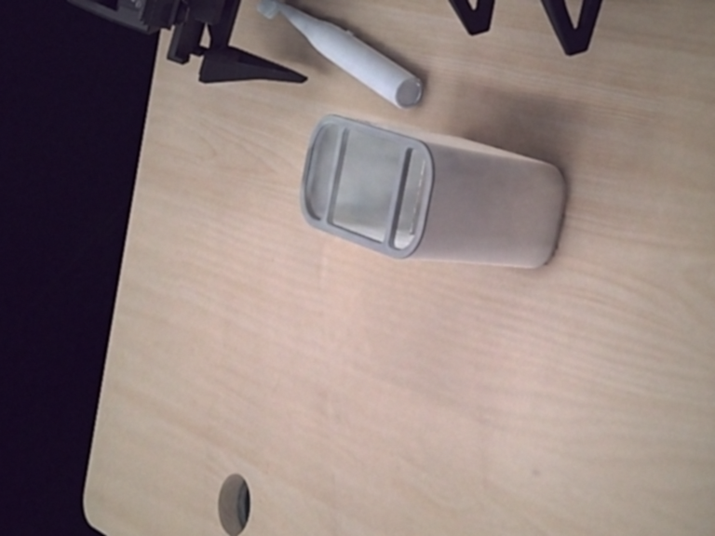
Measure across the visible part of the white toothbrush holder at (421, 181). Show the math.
Actual span ~ 18.4 cm
Edges: (302, 174), (559, 222)
Span in pixels = sqrt((559 - 302)**2 + (222 - 174)**2) = 261 px
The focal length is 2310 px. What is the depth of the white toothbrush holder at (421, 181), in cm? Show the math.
Depth = focal length * actual span / span in pixels = 2310 * 18.4 / 261 = 162.9 cm
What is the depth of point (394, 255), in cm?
147.8
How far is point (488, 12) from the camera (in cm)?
142.4
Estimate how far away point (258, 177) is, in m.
1.84
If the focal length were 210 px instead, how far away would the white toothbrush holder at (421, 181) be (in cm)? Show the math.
Depth = focal length * actual span / span in pixels = 210 * 18.4 / 261 = 14.8 cm
